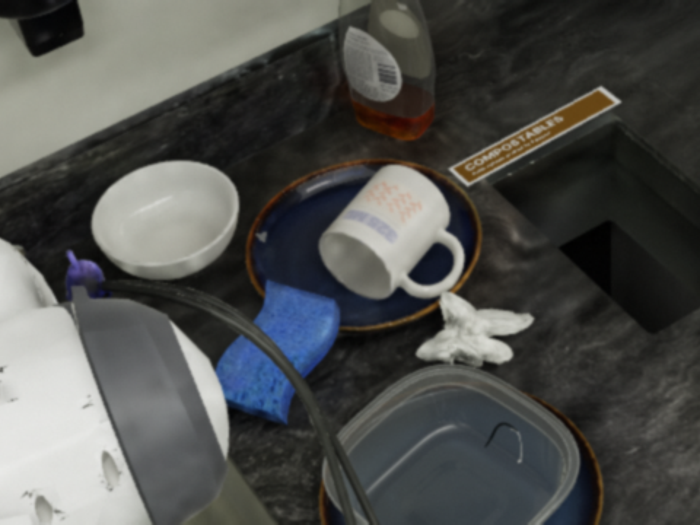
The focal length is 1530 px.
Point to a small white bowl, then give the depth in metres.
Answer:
(184, 206), 1.476 metres

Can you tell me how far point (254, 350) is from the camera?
4.289 ft

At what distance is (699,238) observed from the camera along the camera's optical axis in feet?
4.856

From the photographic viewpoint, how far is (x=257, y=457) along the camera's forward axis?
1275 millimetres

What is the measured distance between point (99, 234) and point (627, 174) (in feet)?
1.750

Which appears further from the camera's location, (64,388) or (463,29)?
(463,29)

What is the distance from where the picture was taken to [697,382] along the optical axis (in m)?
1.273

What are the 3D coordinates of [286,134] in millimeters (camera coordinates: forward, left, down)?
(1544, 64, -129)

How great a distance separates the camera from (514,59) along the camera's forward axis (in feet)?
5.224

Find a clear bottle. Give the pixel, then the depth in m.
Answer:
[384, 34], 1.427 m

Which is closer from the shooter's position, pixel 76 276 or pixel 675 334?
pixel 76 276

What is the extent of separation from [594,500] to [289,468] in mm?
253

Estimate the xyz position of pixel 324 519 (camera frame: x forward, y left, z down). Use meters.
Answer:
(1.193, 0.020, 0.201)

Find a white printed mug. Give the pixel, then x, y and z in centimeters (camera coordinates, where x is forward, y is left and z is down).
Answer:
(388, 215), at (133.3, -3.4, -4.1)

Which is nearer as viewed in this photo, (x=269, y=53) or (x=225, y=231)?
(x=225, y=231)

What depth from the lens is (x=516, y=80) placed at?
5.143ft

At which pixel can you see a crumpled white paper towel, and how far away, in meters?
(460, 325), 1.306 meters

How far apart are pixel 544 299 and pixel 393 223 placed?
154mm

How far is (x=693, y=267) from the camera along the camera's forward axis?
4.976 feet

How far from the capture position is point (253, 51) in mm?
1481

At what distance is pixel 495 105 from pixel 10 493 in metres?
1.005
